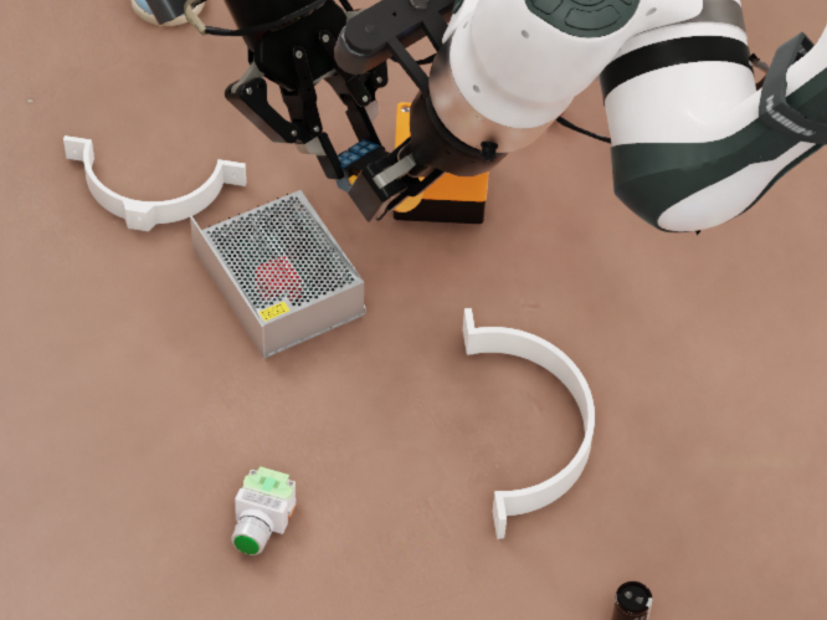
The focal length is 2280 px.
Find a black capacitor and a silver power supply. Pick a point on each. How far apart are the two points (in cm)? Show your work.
Black capacitor: at (631, 601), depth ≈ 164.9 cm
Silver power supply: at (287, 308), depth ≈ 178.2 cm
Offset across the image ≈ 34.0 cm
Depth offset = 178.2 - 164.9 = 13.3 cm
Total distance = sqrt(offset across the image^2 + depth offset^2) = sqrt(34.0^2 + 13.3^2) = 36.5 cm
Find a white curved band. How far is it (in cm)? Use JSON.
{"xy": [509, 336], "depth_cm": 179.9}
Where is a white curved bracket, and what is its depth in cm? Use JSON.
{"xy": [170, 209], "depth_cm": 186.2}
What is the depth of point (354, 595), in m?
1.691
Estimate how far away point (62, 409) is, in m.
1.770
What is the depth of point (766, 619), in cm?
169.8
